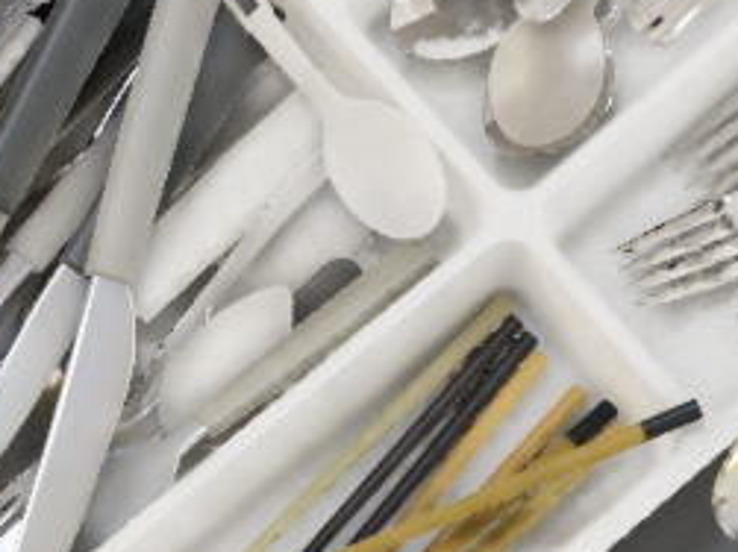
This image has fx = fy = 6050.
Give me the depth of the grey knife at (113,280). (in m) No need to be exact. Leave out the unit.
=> 1.9
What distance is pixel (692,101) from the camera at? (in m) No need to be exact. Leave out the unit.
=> 1.9
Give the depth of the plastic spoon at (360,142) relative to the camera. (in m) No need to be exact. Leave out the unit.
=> 1.9
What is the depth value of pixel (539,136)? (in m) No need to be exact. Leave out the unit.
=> 1.9
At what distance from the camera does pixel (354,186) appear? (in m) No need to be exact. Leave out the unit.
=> 1.9
